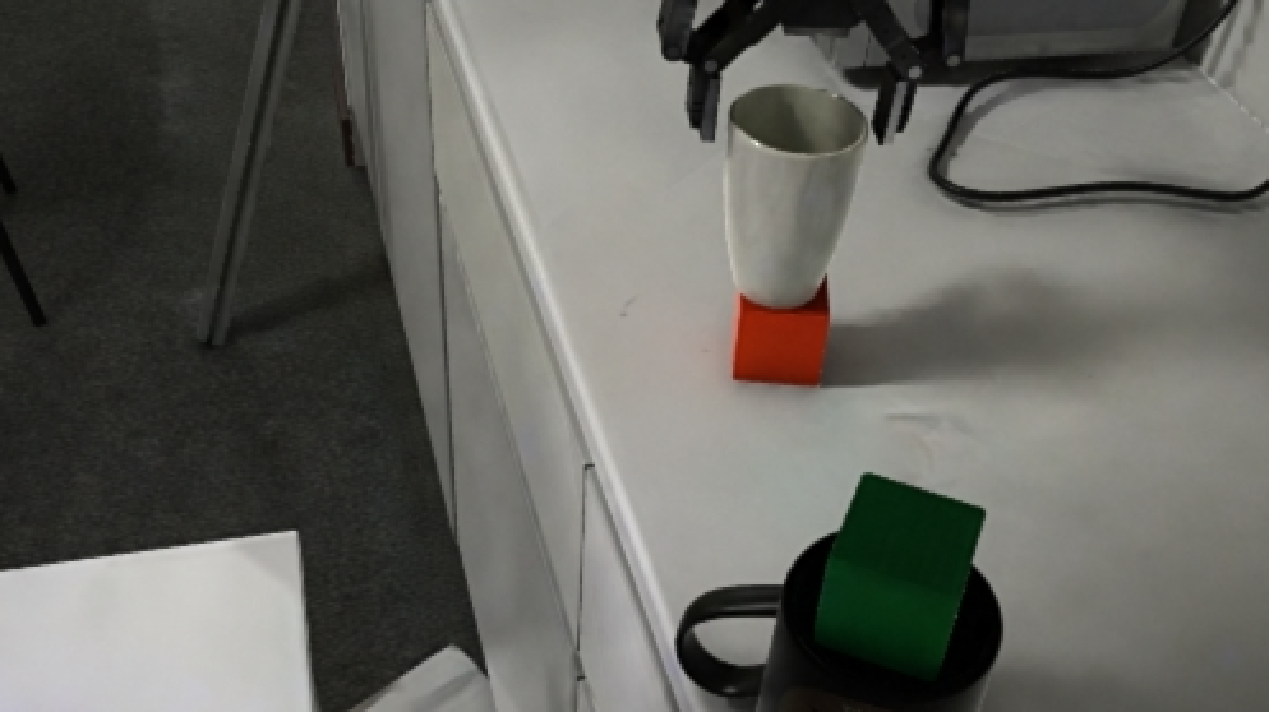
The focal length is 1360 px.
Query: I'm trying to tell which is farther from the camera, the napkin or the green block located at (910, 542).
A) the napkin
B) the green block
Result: A)
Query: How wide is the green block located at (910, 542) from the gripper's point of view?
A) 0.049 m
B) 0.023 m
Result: A)
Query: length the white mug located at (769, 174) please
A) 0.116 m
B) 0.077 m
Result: A)
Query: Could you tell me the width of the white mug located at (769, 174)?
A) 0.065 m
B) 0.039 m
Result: A)
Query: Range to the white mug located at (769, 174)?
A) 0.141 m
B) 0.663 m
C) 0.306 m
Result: B)
